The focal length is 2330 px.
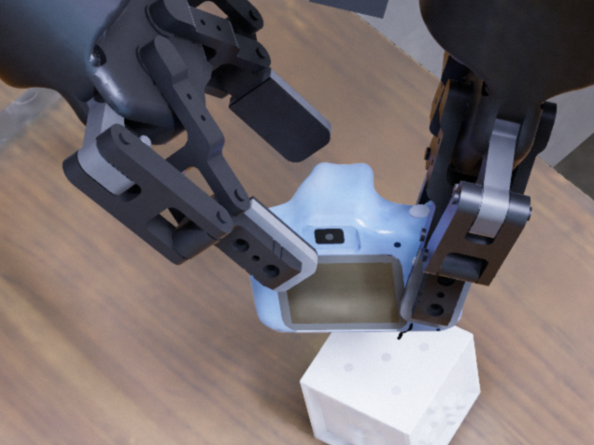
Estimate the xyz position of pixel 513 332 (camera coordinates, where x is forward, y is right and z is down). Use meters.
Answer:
(1.026, 0.095, 0.048)

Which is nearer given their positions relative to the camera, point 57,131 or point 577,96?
point 57,131

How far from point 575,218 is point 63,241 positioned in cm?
23.6

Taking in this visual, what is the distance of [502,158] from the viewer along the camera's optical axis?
796 mm

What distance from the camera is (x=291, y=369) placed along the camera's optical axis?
1.030 metres

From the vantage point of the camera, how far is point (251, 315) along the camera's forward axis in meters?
1.048

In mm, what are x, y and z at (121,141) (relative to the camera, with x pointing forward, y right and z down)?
(788, -59, -27)

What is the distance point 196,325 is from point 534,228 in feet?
0.520

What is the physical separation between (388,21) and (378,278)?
0.893 metres

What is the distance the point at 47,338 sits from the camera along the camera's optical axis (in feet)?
3.462

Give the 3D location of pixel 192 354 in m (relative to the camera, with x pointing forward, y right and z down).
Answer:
(1.041, -0.046, 0.059)

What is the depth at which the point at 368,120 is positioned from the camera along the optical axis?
3.595ft

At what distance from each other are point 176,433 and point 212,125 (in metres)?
0.231

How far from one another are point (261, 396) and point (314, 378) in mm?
64

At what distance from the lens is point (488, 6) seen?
77.3 centimetres

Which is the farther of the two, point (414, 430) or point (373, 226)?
point (414, 430)

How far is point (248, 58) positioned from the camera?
88.5 cm

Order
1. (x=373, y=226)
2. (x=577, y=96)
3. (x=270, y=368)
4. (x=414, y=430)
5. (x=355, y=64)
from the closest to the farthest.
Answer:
(x=373, y=226) → (x=414, y=430) → (x=270, y=368) → (x=355, y=64) → (x=577, y=96)

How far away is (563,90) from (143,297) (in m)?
0.323

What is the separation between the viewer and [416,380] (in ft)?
3.150

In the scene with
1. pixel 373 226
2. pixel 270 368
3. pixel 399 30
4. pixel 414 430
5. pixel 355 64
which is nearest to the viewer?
pixel 373 226

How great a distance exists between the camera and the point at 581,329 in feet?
3.355

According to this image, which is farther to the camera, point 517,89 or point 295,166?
point 295,166
